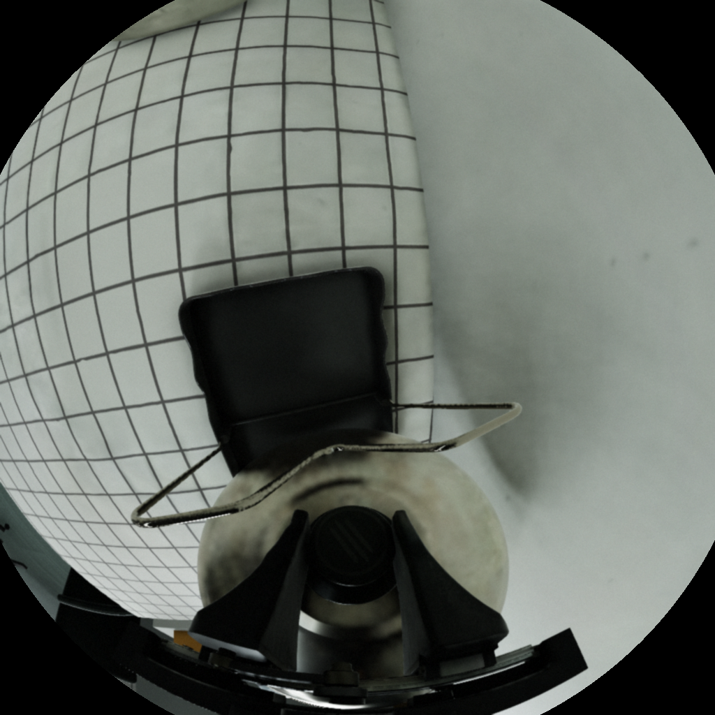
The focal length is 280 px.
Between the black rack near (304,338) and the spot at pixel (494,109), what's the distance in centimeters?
19.7 centimeters.

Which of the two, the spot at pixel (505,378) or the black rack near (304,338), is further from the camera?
The black rack near (304,338).

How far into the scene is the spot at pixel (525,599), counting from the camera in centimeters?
13.8 centimeters.

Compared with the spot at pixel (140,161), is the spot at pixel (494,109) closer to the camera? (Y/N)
Y.

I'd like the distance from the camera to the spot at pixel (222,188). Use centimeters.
14.7 centimeters.

